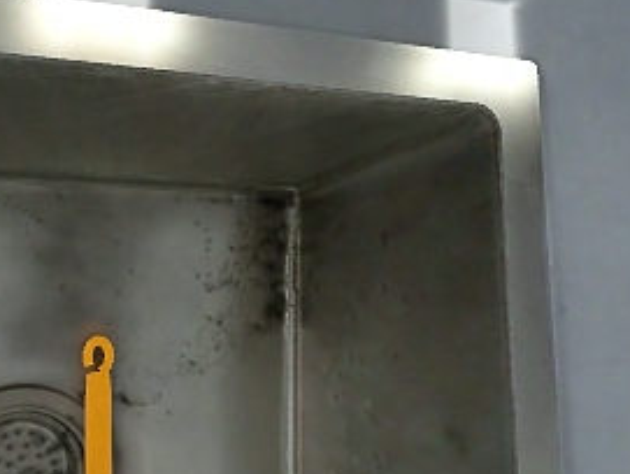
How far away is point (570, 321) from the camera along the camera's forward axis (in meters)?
0.243

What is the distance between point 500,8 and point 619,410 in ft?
0.555

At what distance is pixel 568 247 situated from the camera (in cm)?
24.5

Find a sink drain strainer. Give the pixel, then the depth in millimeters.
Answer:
(3, 461), 298 millimeters

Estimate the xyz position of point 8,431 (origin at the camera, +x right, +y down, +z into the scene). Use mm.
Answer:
(-196, 121, 300)

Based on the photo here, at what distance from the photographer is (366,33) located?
0.682ft

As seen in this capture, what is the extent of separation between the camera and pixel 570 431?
9.38 inches

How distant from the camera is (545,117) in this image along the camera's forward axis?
0.804ft

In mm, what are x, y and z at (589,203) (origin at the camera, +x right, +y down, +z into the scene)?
(105, -16, 252)

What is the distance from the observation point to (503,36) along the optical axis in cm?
23.8

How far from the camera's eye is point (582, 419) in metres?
0.241

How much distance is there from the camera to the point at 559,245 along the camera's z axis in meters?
0.243
